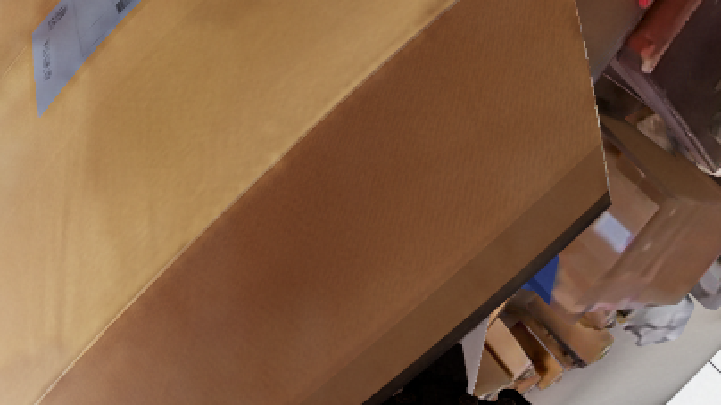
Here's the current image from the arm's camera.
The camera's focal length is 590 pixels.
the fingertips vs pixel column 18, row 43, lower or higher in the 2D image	lower
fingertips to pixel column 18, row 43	left: 19.2 centimeters; up: 9.0 centimeters; forward: 9.3 centimeters
